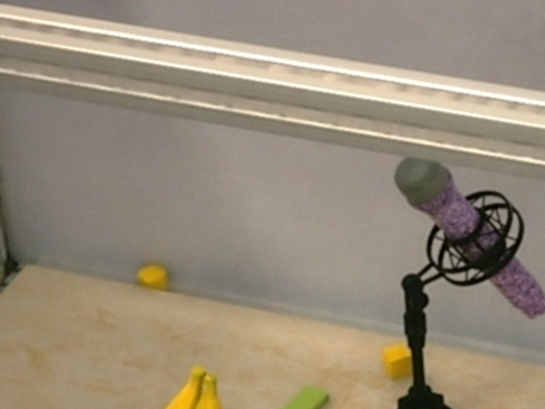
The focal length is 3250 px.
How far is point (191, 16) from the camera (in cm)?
341.5
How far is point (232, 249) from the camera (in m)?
3.586
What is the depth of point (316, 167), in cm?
347.1
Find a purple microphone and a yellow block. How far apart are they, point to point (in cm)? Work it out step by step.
Purple microphone: pixel (450, 212), depth ≈ 319.0 cm
Yellow block: pixel (401, 363), depth ≈ 344.7 cm
Offset in the image plane ≈ 15.2 cm
Depth offset = 344.7 − 319.0 = 25.7 cm
Distance = √(offset in the image plane² + depth offset²) = √(15.2² + 25.7²) = 29.9 cm
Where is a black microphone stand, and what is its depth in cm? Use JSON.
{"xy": [413, 316], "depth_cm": 326.1}
